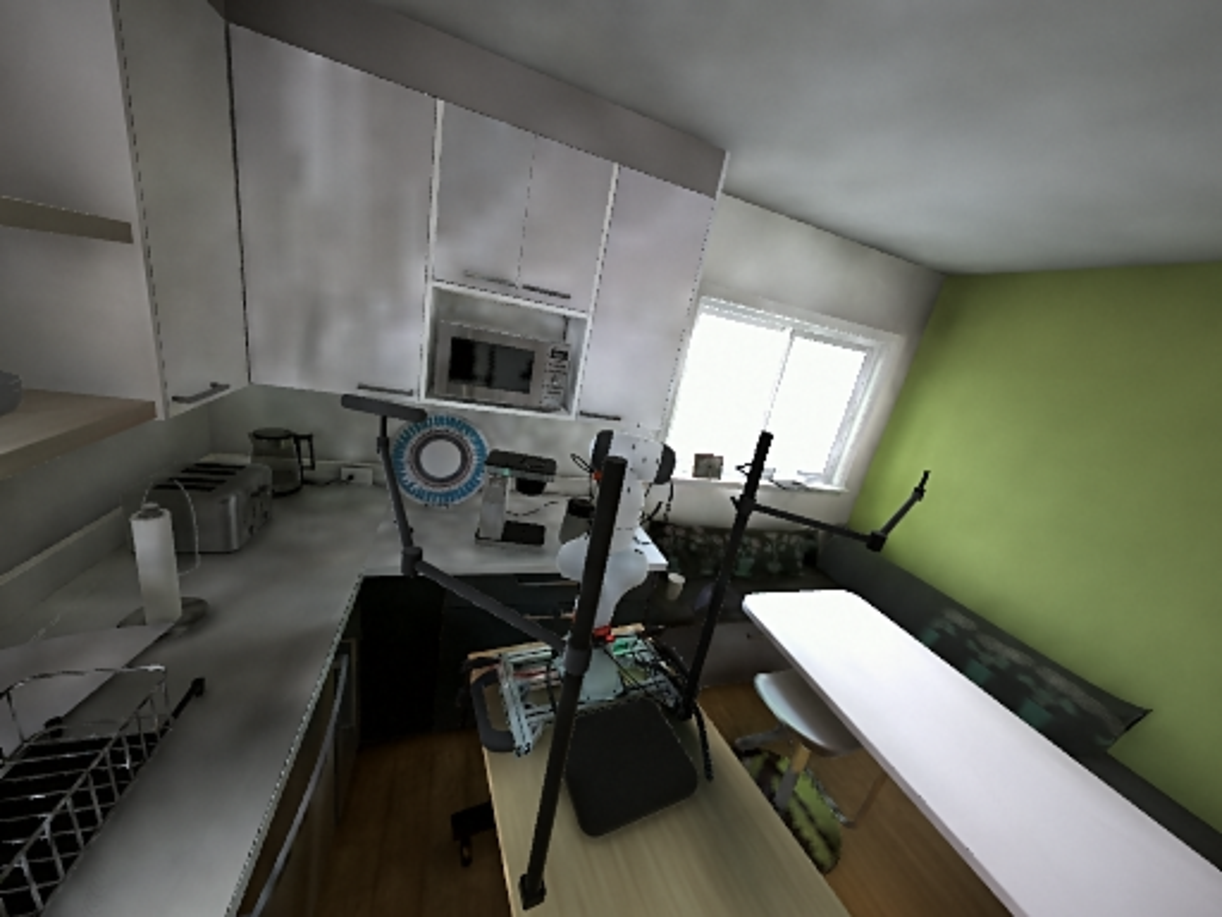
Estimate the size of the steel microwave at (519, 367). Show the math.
True span: about 47.5 cm
Opposite edges: (437, 355), (567, 374)
Span in pixels = sqrt((567 - 437)^2 + (374 - 355)^2) = 131 px
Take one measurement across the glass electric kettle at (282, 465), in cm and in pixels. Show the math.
True span: about 26.6 cm
Opposite edges: (282, 428), (282, 496)
Span in pixels = 496 - 428 = 68 px
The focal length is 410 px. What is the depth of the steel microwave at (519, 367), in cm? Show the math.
Distance from the camera = focal length * true span / span in pixels = 410 * 47.5 / 131 = 148.7 cm
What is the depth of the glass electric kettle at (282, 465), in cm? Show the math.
Distance from the camera = focal length * true span / span in pixels = 410 * 26.6 / 68 = 160.4 cm
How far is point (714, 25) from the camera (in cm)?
94.6
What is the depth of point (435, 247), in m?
1.338
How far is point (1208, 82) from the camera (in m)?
0.833
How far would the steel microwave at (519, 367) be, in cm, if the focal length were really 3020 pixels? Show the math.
Distance from the camera = focal length * true span / span in pixels = 3020 * 47.5 / 131 = 1095.0 cm
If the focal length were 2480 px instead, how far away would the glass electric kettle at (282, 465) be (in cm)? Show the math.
Distance from the camera = focal length * true span / span in pixels = 2480 * 26.6 / 68 = 970.1 cm
